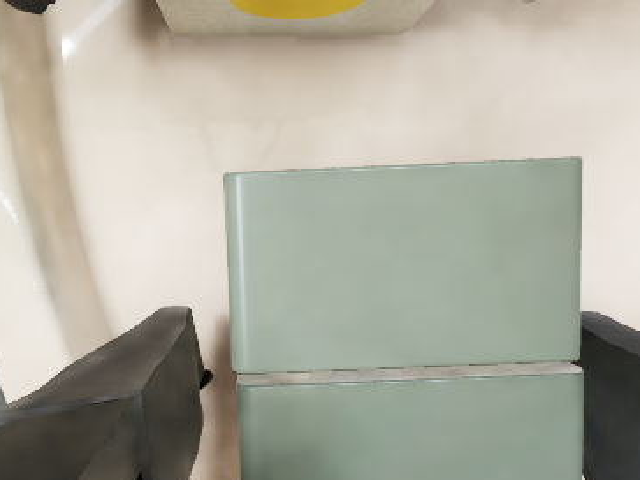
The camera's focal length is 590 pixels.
Tell me the actual length of the grey-green block seen at (452, 229). (Unit: centimetres) Use a full sentence. -> Measured along its longest side, the grey-green block seen at (452, 229) is about 3.6 cm.
How far should the jaws open to grab the grey-green block seen at (452, 229), in centimetres? Use a full sentence. -> The breadth of the grey-green block seen at (452, 229) is about 2.1 cm.
Depth reading at the grey-green block seen at (452, 229), in centimetres? Use a full sentence. -> From where the picture was taken, the grey-green block seen at (452, 229) is about 6.0 cm away.
